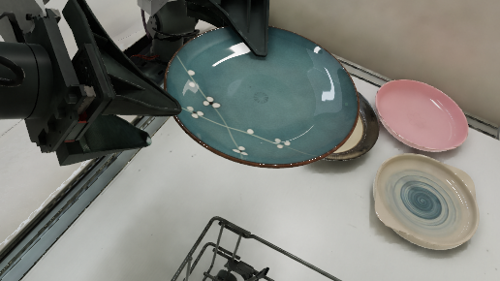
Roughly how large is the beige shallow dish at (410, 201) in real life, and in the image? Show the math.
Physical span ~ 18.8 cm
Edge pixels: (374, 181), (478, 222)
Span in pixels = sqrt((478 - 374)**2 + (222 - 181)**2) = 112 px
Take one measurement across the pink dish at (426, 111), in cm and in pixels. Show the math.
Physical span ~ 20.0 cm
Edge pixels: (376, 93), (465, 138)
Span in pixels = sqrt((465 - 376)**2 + (138 - 93)**2) = 100 px
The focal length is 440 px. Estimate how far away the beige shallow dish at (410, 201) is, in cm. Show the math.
Distance = focal length * physical span / span in pixels = 440 * 18.8 / 112 = 73.9 cm
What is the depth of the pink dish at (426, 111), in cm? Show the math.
Distance = focal length * physical span / span in pixels = 440 * 20.0 / 100 = 88.0 cm
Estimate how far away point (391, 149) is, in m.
0.876
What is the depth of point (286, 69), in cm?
52.8
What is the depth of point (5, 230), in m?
0.631
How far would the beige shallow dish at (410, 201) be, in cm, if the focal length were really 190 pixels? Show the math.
Distance = focal length * physical span / span in pixels = 190 * 18.8 / 112 = 31.9 cm
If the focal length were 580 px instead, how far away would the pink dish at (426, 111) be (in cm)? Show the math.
Distance = focal length * physical span / span in pixels = 580 * 20.0 / 100 = 116.0 cm
